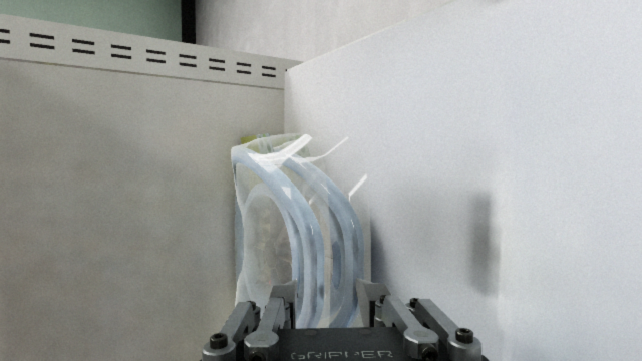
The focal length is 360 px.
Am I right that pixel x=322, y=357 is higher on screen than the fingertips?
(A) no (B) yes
(A)
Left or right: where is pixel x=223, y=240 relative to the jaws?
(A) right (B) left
(B)
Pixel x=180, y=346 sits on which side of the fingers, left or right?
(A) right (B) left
(B)
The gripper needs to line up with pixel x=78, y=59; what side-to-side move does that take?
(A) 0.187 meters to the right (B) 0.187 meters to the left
(B)
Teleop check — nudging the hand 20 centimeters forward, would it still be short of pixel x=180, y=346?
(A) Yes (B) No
(B)
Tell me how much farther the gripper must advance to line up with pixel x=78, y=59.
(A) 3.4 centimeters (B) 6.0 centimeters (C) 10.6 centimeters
(B)
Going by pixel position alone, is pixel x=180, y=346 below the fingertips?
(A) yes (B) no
(A)
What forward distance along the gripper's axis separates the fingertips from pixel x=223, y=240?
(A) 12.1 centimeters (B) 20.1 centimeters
(A)
